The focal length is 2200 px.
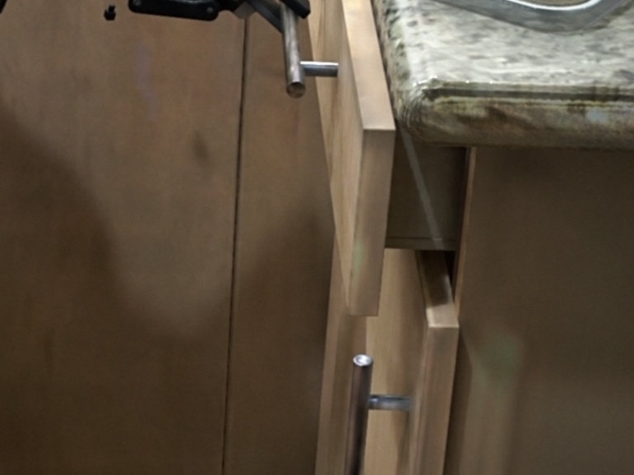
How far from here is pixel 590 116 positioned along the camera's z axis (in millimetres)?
1167

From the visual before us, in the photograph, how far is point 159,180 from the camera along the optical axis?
1839mm

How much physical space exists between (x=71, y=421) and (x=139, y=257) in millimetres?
182

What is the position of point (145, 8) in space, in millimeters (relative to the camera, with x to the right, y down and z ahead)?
(-111, -147, 1414)

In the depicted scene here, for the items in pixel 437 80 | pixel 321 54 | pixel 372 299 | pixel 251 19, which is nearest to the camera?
pixel 437 80

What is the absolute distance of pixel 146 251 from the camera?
6.147 ft

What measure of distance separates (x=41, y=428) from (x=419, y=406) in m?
0.745

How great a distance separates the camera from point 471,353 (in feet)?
4.192

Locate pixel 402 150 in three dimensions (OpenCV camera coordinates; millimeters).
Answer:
(49, -50, 1261)

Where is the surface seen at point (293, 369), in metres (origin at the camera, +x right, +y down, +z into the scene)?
(-0.021, 0.116, 1.944)

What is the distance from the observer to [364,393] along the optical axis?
132.6 cm

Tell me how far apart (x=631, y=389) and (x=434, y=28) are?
0.821 feet

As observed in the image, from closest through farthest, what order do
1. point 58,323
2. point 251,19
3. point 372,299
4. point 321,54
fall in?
point 372,299
point 321,54
point 251,19
point 58,323

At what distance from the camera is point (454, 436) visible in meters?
1.306

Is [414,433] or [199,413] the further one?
[199,413]

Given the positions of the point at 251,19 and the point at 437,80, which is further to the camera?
the point at 251,19

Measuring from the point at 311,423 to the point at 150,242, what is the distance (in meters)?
0.237

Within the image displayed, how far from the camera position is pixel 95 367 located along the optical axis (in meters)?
1.932

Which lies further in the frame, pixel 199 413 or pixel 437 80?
pixel 199 413

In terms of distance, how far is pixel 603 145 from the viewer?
46.32 inches

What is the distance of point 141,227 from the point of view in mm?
1861

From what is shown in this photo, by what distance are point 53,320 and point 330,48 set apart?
57.7 cm

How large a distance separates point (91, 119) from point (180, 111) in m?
0.073
